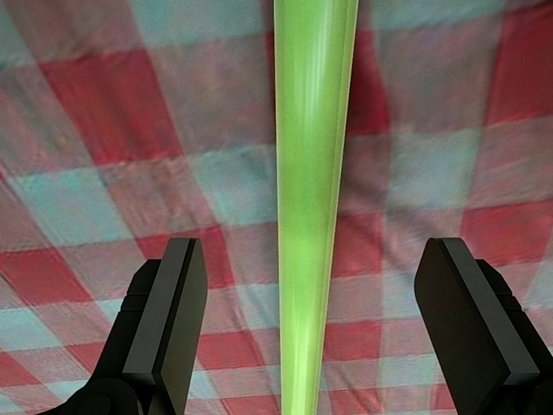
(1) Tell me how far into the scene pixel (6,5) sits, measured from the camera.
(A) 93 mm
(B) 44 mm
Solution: A
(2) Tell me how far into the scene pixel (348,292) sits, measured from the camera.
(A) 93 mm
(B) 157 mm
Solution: B
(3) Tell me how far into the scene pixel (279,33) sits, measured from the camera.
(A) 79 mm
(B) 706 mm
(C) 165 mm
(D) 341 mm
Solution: A
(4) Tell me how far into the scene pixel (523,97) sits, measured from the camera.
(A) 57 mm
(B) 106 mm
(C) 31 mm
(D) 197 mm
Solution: B
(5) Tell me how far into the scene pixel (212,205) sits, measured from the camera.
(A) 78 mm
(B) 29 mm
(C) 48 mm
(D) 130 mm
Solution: D
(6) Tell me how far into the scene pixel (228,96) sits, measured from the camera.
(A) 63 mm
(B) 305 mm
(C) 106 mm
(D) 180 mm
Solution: C
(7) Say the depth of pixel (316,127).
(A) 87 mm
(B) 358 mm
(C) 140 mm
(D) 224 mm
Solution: A
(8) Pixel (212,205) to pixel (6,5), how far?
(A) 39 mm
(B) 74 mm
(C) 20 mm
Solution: B
